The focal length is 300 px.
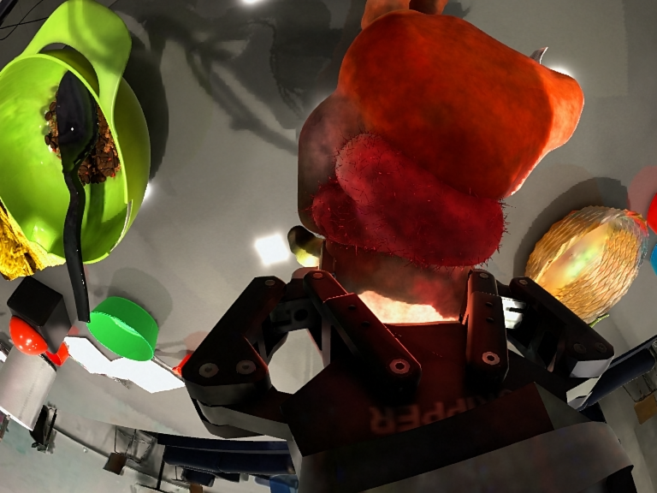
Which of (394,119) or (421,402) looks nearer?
(421,402)

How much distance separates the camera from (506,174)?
0.254ft

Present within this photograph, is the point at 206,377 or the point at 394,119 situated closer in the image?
the point at 206,377

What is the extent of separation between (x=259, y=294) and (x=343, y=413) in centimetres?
5.5

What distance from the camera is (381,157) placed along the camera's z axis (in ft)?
0.307

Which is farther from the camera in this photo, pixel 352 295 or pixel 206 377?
pixel 352 295

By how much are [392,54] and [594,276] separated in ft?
1.523

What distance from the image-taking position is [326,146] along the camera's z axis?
0.384 feet

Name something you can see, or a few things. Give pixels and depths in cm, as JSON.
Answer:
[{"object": "push button box", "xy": [46, 315], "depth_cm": 33.8}, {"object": "white paper napkin", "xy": [78, 347], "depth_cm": 48.6}, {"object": "green container", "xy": [130, 324], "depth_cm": 34.1}, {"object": "black spoon", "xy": [73, 149], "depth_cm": 19.9}, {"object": "beans", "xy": [102, 169], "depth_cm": 23.7}]

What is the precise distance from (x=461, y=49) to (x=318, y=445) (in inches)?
4.65

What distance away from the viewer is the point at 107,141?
225mm

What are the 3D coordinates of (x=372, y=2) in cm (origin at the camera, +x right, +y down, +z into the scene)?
(1.7, -9.5, 9.0)

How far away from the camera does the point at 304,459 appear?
52 millimetres

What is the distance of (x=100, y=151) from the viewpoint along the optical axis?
226mm

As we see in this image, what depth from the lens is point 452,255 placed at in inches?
3.43

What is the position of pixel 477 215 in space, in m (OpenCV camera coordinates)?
(0.043, -0.009, 0.080)

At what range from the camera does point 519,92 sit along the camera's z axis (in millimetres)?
75

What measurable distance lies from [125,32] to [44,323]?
47.4cm
